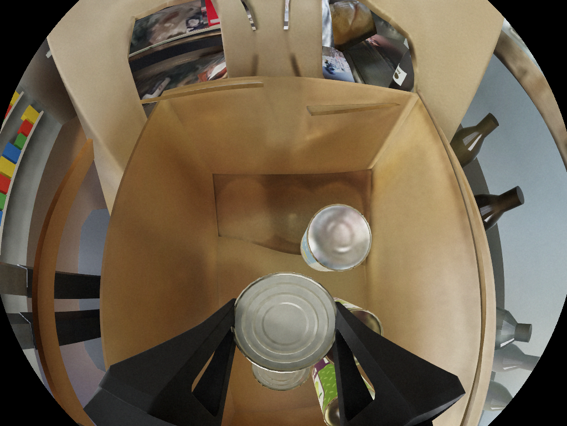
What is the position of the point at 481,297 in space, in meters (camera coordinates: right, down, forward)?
(0.115, 0.049, 0.070)

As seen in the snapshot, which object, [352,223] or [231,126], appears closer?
[231,126]

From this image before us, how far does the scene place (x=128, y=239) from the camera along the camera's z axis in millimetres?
97

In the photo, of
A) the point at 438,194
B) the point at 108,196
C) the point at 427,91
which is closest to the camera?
the point at 438,194

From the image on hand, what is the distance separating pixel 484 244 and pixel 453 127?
0.142 meters

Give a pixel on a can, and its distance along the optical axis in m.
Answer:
(270, 313), 0.093 m

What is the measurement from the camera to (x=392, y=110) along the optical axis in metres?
0.137

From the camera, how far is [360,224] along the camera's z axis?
7.46 inches

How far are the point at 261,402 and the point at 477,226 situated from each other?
1.060 ft

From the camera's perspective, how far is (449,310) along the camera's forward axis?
0.315 ft

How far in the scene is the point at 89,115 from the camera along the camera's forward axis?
12.5cm

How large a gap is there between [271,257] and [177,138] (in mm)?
182

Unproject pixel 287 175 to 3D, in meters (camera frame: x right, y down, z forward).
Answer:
(0.005, -0.048, 0.253)

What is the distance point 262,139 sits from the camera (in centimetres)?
18.8

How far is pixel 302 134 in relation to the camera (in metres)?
0.177

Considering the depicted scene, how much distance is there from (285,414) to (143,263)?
0.276 metres

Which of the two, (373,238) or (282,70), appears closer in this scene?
(282,70)

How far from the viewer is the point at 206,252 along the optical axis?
226mm
